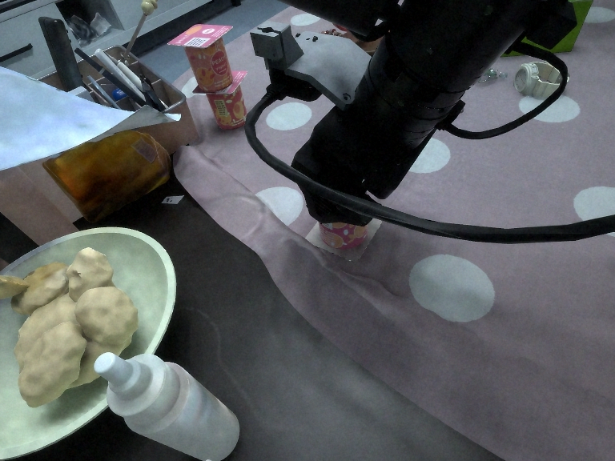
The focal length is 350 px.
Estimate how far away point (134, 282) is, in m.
0.339
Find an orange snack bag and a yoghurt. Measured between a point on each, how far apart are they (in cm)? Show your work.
Orange snack bag: pixel (125, 163), depth ~ 38.0 cm
Yoghurt: pixel (215, 66), depth ~ 44.9 cm
Gap across the image ~ 15.9 cm
Depth gap = 44.9 - 38.0 = 6.9 cm
Straight-line distance = sqrt(gap across the image**2 + depth gap**2) = sqrt(15.9**2 + 6.9**2) = 17.3 cm
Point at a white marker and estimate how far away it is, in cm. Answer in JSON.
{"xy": [106, 62], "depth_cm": 43.2}
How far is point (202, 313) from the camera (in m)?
0.330
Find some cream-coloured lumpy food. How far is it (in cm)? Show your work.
Position in the image: (99, 315)
Edge pixels: (17, 341), (132, 304)
Size in pixels = sqrt((132 - 17)**2 + (341 - 304)**2) = 121 px
Physical size ~ 9.3 cm
Distance = focal length * physical size / size in pixels = 350 * 9.3 / 121 = 26.9 cm
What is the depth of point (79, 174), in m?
0.347
